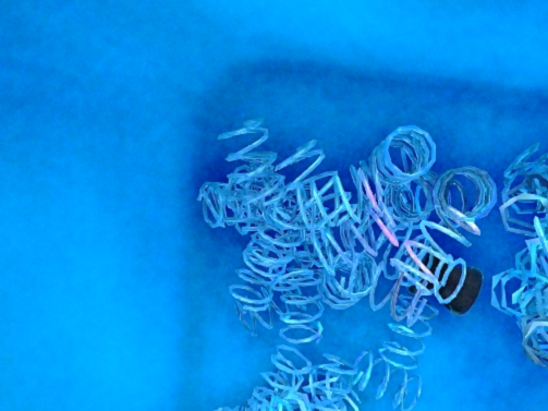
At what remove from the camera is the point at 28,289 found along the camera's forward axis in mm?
61

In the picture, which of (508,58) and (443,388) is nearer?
(508,58)

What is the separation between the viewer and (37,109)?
5.8cm

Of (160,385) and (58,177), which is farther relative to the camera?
(160,385)

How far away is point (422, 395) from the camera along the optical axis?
0.098 metres

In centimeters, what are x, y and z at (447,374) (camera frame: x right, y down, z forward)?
(3.0, 3.0, 9.7)

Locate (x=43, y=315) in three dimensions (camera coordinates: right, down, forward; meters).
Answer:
(-0.026, 0.012, 0.064)

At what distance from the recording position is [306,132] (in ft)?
0.302

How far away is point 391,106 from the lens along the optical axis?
9.0 cm

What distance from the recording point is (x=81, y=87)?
64mm

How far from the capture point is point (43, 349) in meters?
0.064

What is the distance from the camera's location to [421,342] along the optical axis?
0.093m

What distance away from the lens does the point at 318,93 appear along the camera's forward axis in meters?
0.091

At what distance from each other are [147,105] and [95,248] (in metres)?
0.021

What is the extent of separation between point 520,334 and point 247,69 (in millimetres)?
64

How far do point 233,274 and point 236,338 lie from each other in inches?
0.47

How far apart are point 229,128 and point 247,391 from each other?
48mm

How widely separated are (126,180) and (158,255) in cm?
1.6

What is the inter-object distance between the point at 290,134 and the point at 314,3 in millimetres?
31

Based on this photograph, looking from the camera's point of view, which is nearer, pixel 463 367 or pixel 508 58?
pixel 508 58

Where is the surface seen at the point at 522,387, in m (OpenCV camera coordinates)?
(0.043, 0.032, 0.095)
